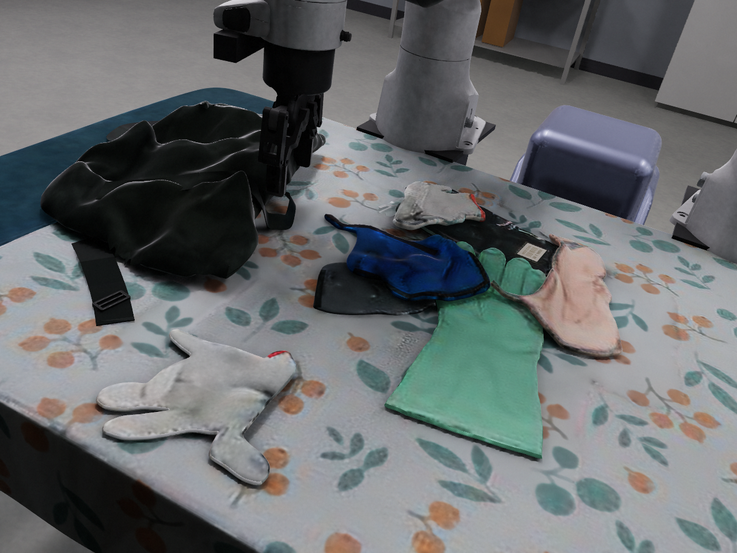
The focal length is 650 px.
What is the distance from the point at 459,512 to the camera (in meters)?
0.478

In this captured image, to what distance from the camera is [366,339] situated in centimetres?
62.5

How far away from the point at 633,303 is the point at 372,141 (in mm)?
477

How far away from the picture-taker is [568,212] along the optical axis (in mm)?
916

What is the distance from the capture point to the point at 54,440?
49.1 centimetres

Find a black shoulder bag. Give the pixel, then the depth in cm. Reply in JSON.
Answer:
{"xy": [168, 203], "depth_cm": 69.1}

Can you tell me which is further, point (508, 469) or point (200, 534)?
point (508, 469)

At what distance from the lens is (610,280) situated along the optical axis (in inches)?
30.64

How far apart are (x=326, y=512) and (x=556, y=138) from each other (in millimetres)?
821

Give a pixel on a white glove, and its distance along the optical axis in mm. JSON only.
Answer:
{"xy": [237, 393], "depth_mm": 529}

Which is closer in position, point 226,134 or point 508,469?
point 508,469

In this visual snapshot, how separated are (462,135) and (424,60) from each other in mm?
152

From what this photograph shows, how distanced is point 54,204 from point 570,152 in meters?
0.785

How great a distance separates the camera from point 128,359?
0.559 metres

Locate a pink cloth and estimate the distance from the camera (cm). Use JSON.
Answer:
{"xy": [558, 311], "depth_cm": 69.4}

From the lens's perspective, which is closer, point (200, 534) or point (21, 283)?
point (200, 534)

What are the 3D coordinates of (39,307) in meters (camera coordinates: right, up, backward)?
(-0.302, -0.028, -0.599)

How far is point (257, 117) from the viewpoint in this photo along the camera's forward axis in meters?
0.847

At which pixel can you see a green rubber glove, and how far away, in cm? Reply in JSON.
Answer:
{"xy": [499, 374], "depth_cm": 60.1}

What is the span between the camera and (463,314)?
2.195 feet

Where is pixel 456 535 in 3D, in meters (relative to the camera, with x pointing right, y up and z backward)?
(0.062, -0.183, -0.462)
